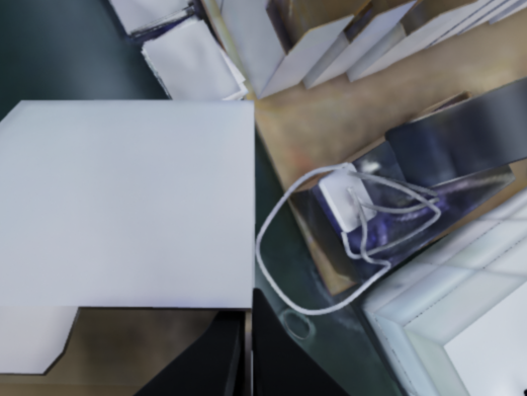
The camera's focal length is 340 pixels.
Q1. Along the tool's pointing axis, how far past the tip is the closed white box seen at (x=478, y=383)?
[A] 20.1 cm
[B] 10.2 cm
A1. [B]

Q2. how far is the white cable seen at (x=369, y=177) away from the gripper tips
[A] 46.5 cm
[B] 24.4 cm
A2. [B]

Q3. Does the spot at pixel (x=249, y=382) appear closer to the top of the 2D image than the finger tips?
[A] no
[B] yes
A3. [A]

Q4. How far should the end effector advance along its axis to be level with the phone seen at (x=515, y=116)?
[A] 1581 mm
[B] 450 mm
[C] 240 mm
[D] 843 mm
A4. [C]

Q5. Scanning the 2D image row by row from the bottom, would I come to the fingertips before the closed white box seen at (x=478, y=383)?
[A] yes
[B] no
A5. [B]

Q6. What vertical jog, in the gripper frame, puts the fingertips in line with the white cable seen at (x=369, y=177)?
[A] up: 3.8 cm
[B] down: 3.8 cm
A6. [B]

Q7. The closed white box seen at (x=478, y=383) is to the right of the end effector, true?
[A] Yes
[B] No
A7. [A]

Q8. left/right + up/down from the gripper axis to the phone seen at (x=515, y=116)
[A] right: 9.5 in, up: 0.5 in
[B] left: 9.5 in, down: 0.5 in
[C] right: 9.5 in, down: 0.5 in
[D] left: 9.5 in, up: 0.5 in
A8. [A]

